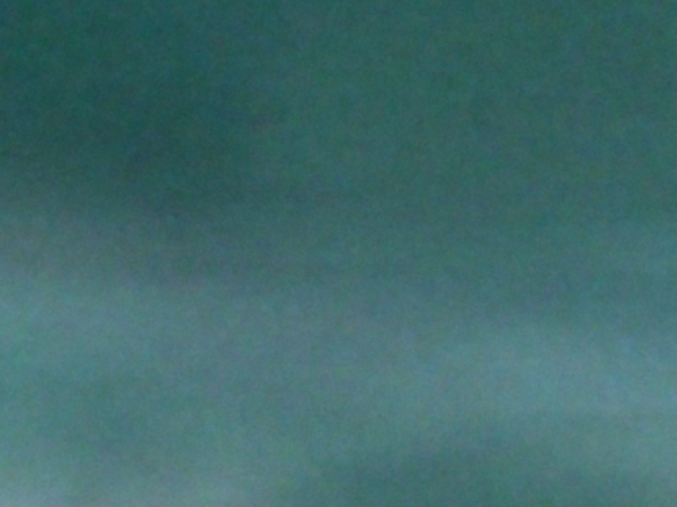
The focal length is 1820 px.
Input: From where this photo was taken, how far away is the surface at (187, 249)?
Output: It's 214 mm away.
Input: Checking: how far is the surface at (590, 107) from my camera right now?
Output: About 219 mm from the camera.
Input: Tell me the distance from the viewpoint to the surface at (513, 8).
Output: About 219 mm from the camera.
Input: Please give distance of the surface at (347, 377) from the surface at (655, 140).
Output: The distance is about 47 mm.
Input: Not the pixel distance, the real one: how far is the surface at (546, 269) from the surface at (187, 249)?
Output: Estimated: 43 mm.
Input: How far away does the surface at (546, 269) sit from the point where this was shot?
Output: It's roughly 217 mm from the lens.
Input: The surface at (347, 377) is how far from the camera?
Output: The depth is 215 mm.
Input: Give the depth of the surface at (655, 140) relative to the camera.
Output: 219 mm from the camera.
